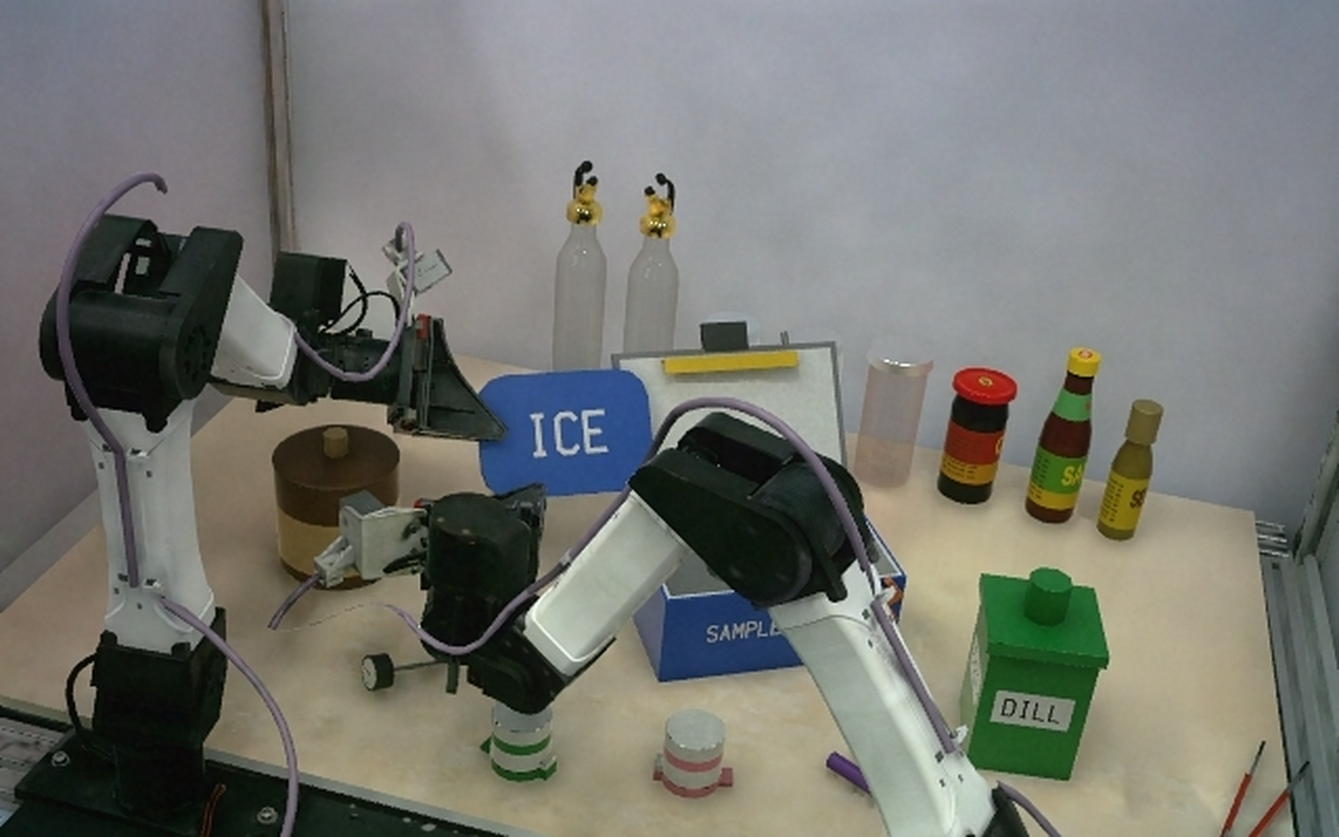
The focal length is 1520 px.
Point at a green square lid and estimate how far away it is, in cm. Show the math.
Position in the image: (1034, 628)
Edges: (981, 606), (1102, 622)
Size in pixels = sqrt((1102 - 981)^2 + (622 - 606)^2) = 122 px
Real size: about 9.7 cm
Distance from the camera = focal length * real size / size in pixels = 1520 * 9.7 / 122 = 120.9 cm
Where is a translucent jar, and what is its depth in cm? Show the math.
Position in the image: (894, 415)
Edges: (860, 422), (918, 433)
Size in pixels = sqrt((918 - 860)^2 + (433 - 422)^2) = 59 px
Real size: about 6.2 cm
Distance from the camera = focal length * real size / size in pixels = 1520 * 6.2 / 59 = 159.7 cm
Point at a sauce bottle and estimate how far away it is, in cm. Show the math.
Position in the image: (1074, 427)
Edges: (1037, 442), (1087, 454)
Size in pixels = sqrt((1087 - 1037)^2 + (454 - 442)^2) = 51 px
Real size: about 5.1 cm
Distance from the camera = focal length * real size / size in pixels = 1520 * 5.1 / 51 = 152.0 cm
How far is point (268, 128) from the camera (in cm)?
174.4
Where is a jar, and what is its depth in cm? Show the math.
Position in the image: (971, 457)
Edges: (943, 445), (999, 457)
Size in pixels = sqrt((999 - 943)^2 + (457 - 445)^2) = 57 px
Real size: about 5.9 cm
Distance from the camera = focal length * real size / size in pixels = 1520 * 5.9 / 57 = 157.3 cm
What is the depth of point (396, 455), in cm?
139.2
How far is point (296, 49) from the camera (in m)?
1.726
